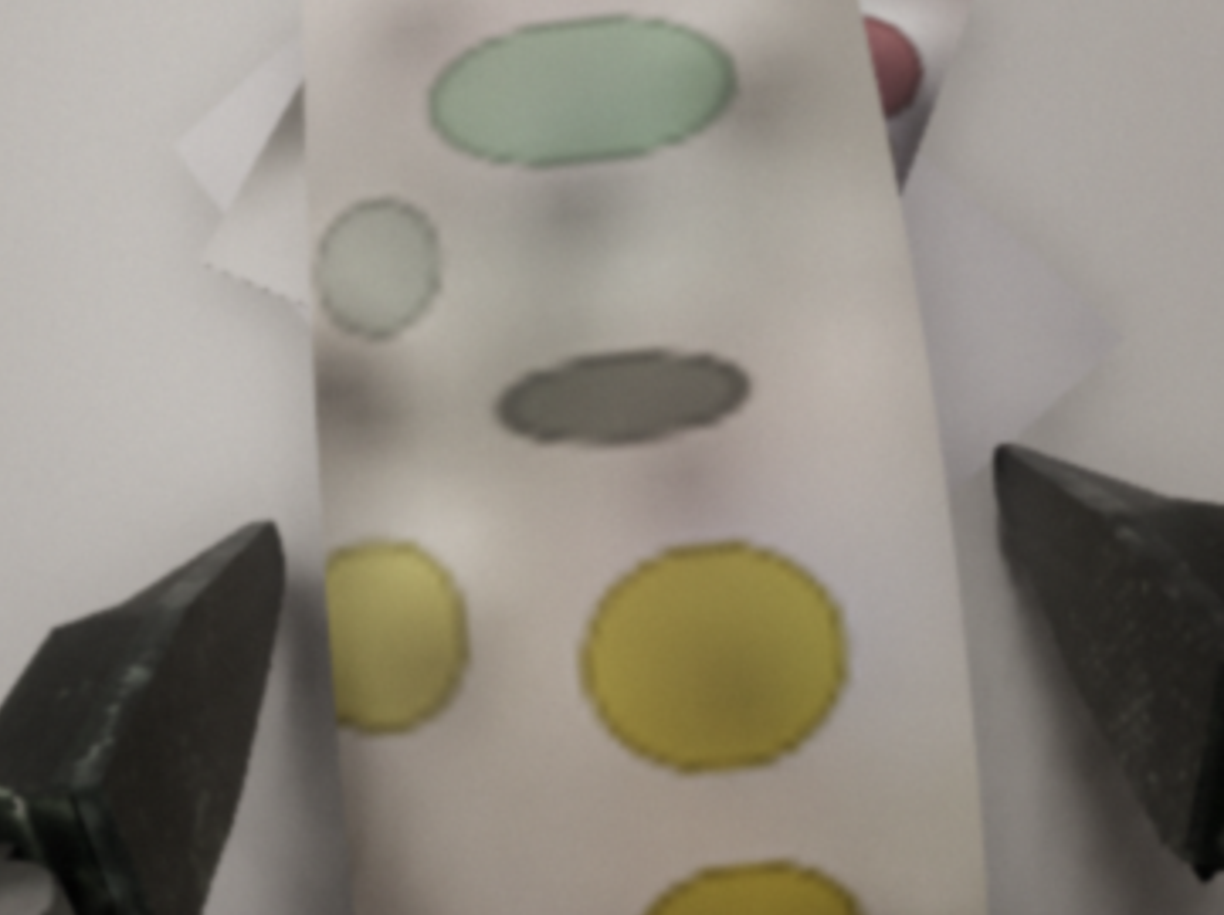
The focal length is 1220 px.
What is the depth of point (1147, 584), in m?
0.090
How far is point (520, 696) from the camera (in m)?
0.135
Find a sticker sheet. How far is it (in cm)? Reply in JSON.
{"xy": [693, 364], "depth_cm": 13.8}
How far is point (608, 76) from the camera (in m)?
0.145
